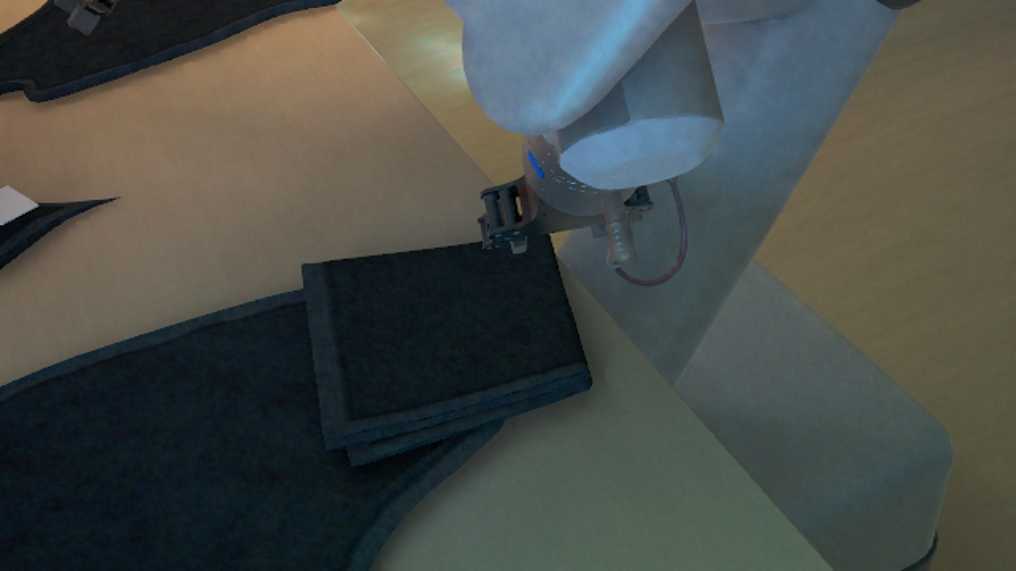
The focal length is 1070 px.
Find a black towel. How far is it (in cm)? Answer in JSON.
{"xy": [30, 214], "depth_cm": 77.3}
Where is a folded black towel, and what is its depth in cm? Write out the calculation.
Location: (408, 329)
Opposite edges: (314, 366), (577, 331)
Size in pixels = √((577 - 314)² + (366 - 331)²) = 265 px
Physical size ≈ 15.1 cm
Distance = focal length · physical size / size in pixels = 1070 · 15.1 / 265 = 61.0 cm
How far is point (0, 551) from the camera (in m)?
0.54
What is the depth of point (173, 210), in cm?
78.1
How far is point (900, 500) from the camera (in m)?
1.11
